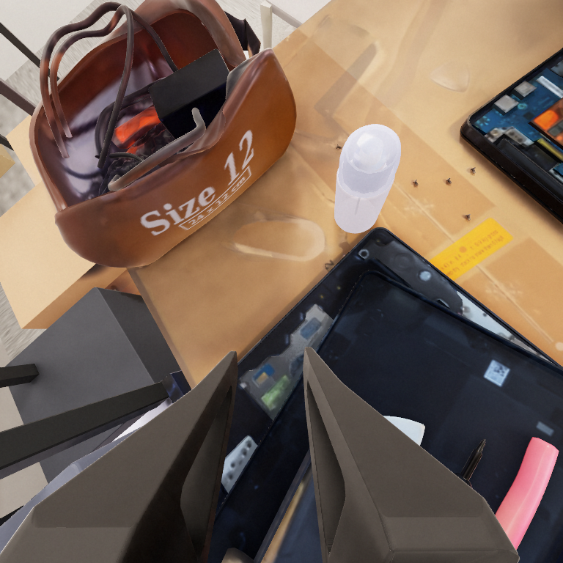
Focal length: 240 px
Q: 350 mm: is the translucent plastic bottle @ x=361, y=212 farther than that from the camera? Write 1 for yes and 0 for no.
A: 0
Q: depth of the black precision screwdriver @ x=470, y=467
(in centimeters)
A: ~16.1 cm
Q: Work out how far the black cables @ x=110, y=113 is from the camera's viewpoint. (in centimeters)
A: ~22.7 cm
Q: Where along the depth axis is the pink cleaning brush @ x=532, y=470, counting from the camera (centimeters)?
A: ~15.5 cm
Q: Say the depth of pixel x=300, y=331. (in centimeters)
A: ~21.7 cm
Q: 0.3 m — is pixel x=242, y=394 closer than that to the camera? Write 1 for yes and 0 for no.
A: 1
